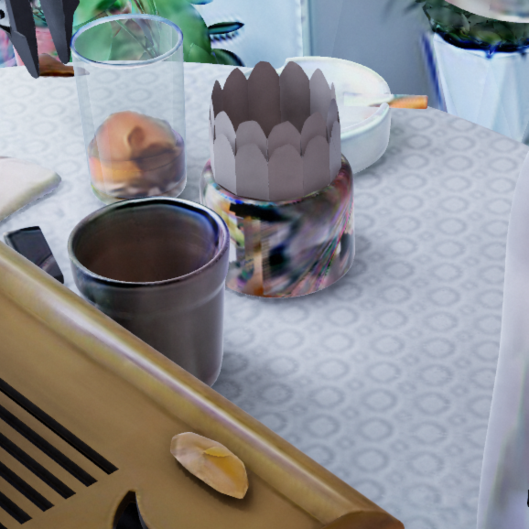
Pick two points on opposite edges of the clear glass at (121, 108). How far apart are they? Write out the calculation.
True size ≈ 5.4 cm
Edge pixels: (79, 113), (184, 101)
Apparent size = √((184 − 79)² + (113 − 101)²) = 106 px
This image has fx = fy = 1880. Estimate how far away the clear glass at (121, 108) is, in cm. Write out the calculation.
Depth = focal length × true size ÷ apparent size = 1880 × 5.4 ÷ 106 = 95.8 cm
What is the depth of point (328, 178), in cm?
89.2
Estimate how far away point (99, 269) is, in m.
0.859
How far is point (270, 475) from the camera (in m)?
0.702
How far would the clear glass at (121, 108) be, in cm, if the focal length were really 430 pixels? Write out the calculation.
Depth = focal length × true size ÷ apparent size = 430 × 5.4 ÷ 106 = 21.9 cm
